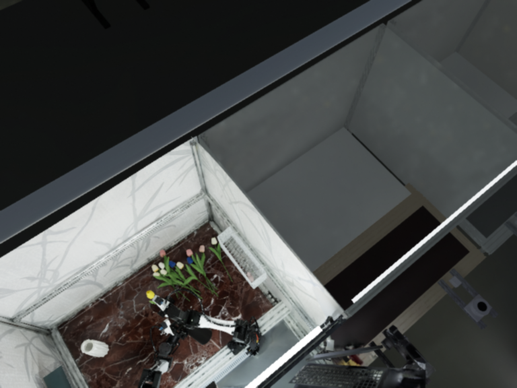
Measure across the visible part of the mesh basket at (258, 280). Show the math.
Physical size ≈ 36.2 cm
Edges: (223, 231), (262, 281)
Apparent size = sqrt((262 - 223)^2 + (281 - 231)^2) = 63 px
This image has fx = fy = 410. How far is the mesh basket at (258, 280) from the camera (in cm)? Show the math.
Distance = focal length * physical size / apparent size = 410 * 36.2 / 63 = 235.6 cm
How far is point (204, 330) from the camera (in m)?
2.319
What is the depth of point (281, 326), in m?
2.461
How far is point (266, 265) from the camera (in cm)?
223.1
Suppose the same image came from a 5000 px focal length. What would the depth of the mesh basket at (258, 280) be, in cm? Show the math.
Distance = focal length * physical size / apparent size = 5000 * 36.2 / 63 = 2873.0 cm
